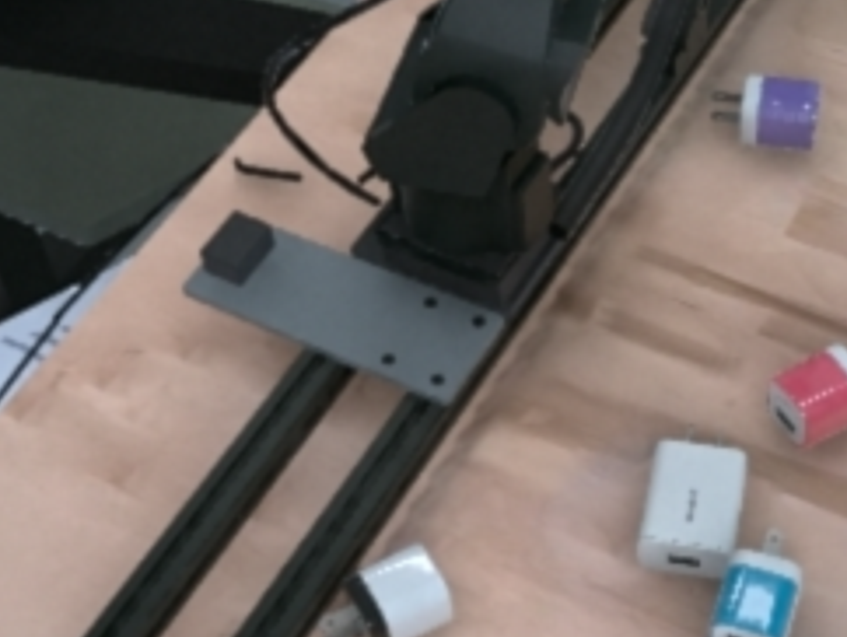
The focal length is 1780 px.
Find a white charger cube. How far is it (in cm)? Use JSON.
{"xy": [698, 516], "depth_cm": 71.8}
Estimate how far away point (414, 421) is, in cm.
77.1
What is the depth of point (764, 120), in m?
0.855
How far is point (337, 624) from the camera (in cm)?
70.4
